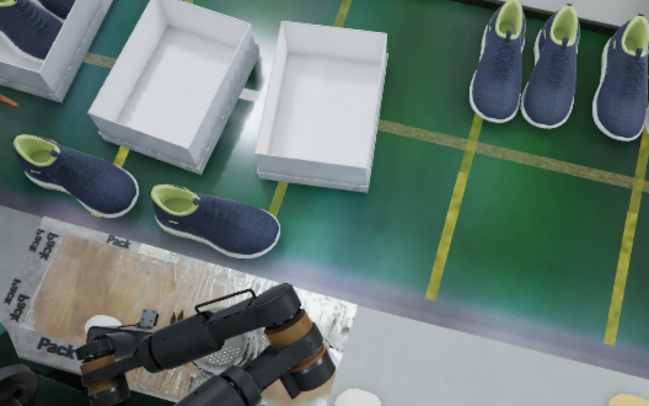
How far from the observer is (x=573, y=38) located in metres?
1.645

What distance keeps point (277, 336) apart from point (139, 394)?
0.959 m

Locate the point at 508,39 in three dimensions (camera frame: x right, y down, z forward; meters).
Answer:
(0.376, -0.334, 1.619)

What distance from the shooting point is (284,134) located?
5.555 feet

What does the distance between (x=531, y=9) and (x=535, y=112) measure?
27.0 cm

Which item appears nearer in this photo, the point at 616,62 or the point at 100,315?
the point at 100,315

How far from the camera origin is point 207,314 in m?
1.152

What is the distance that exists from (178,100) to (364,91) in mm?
401

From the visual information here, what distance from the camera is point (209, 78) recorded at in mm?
1746

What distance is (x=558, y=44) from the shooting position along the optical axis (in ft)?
5.313

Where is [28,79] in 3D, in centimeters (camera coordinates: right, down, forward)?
(-61.7, -25.8, 168.3)

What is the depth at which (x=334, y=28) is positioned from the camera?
1645mm

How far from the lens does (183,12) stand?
5.639 feet

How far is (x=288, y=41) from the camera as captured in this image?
1.720 metres

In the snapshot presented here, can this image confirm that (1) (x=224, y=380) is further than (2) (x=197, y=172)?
No

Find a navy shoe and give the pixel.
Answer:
[543,99]

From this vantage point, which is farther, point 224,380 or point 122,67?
point 122,67

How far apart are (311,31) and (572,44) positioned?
0.541m
